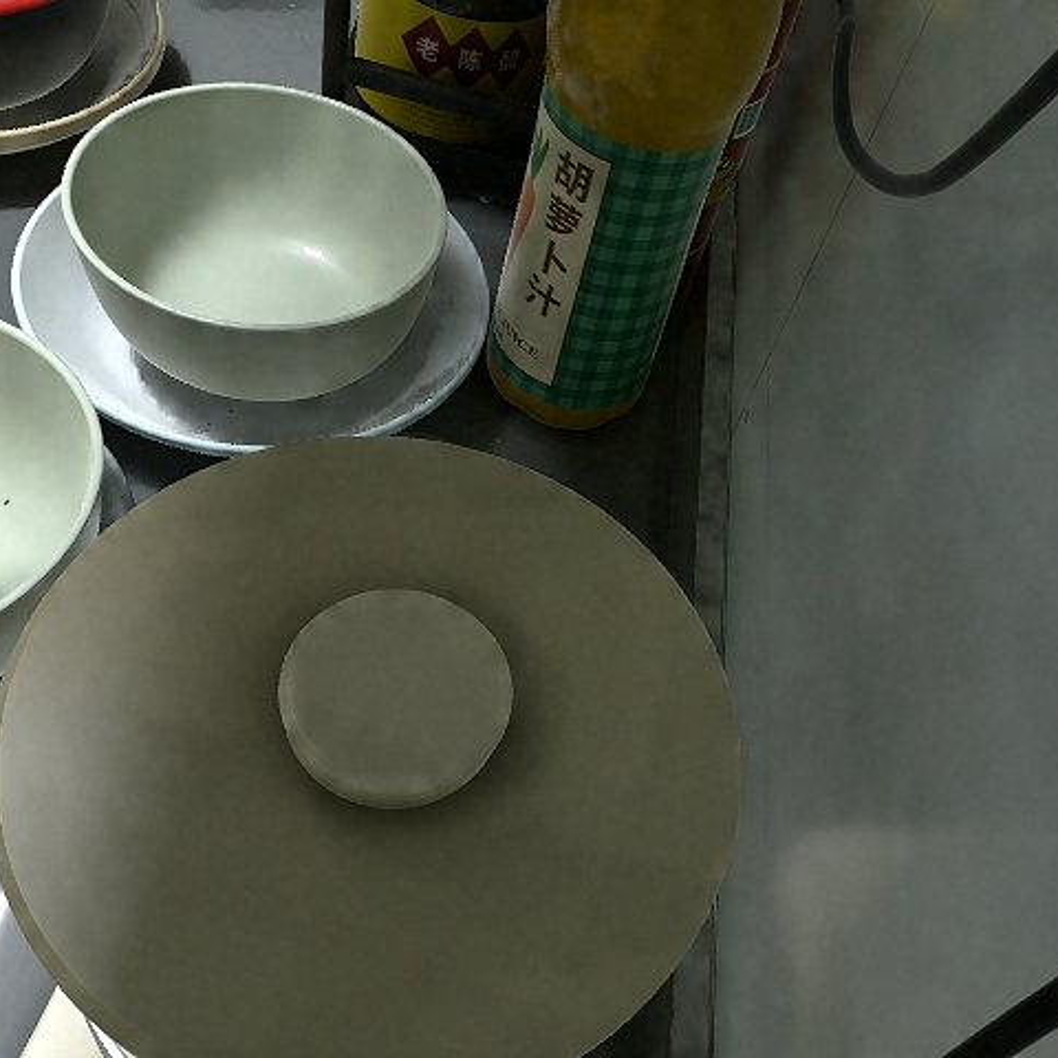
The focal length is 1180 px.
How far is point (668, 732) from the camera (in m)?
0.25
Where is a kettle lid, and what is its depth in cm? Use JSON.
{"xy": [541, 799], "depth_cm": 23.5}
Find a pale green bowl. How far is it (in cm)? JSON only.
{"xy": [254, 210], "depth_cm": 55.4}
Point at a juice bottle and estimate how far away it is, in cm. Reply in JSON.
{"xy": [607, 148], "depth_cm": 42.9}
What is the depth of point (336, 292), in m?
0.55
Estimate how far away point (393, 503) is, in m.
0.27
